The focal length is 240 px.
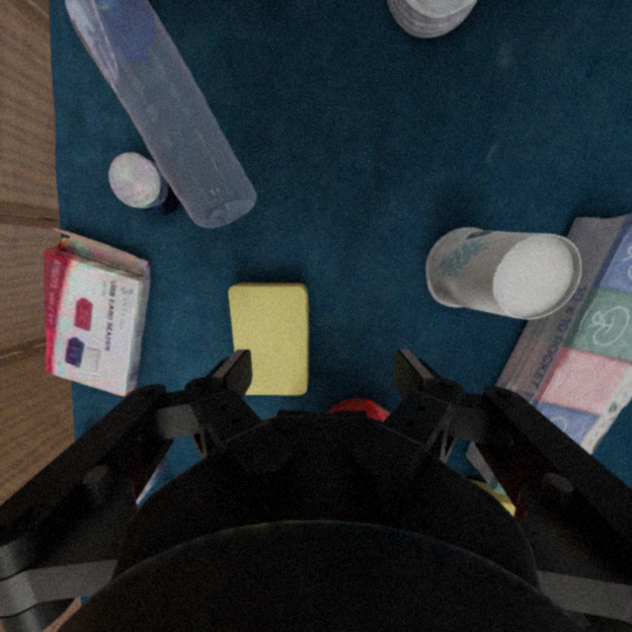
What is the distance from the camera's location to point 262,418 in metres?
0.28

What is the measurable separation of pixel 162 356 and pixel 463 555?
0.30m

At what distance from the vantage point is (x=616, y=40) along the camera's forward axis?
0.19 m

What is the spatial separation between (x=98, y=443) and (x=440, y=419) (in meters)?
0.10

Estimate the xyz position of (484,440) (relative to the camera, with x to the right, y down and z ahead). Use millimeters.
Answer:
(64, 48, 92)

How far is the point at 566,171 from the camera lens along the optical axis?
21.1cm

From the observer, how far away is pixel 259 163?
216mm

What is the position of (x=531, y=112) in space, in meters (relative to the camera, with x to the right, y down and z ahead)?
(0.179, -0.169, 0.201)

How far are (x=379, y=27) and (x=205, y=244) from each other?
0.741ft

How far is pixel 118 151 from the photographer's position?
0.22 metres

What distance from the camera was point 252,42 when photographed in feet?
0.64

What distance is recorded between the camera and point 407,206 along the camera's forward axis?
22.2cm

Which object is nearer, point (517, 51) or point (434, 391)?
point (434, 391)

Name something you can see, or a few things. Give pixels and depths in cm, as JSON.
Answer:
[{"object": "yellow sponge", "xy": [269, 310], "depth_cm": 22.1}, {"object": "white paper cup", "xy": [503, 272], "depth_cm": 15.5}, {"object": "translucent plastic bottle", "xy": [211, 196], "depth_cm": 17.1}]

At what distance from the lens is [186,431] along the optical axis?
9.8cm

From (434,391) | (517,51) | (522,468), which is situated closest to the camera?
(522,468)

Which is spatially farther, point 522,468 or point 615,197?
point 615,197

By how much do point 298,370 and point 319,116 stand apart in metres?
0.23
